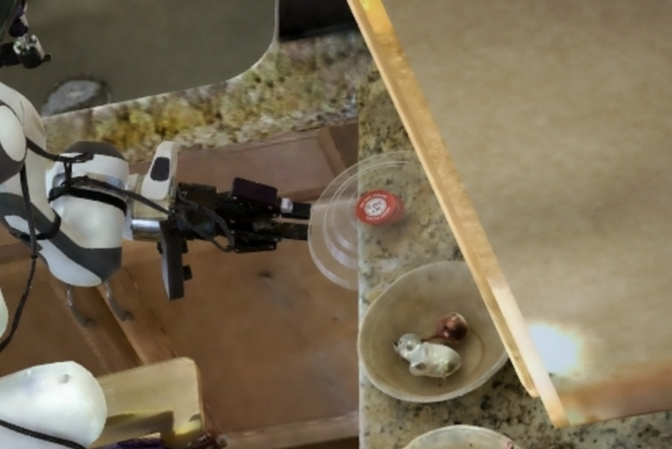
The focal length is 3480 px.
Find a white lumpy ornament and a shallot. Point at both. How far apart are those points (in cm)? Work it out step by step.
White lumpy ornament: pixel (443, 366), depth ≈ 427.0 cm
Shallot: pixel (447, 322), depth ≈ 429.9 cm
Gap across the image ≈ 5.5 cm
Depth gap = 429.9 - 427.0 = 2.9 cm
Total distance = √(gap across the image² + depth gap²) = √(5.5² + 2.9²) = 6.2 cm
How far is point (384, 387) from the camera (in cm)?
425.1
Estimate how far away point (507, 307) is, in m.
3.458
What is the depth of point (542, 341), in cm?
350.4
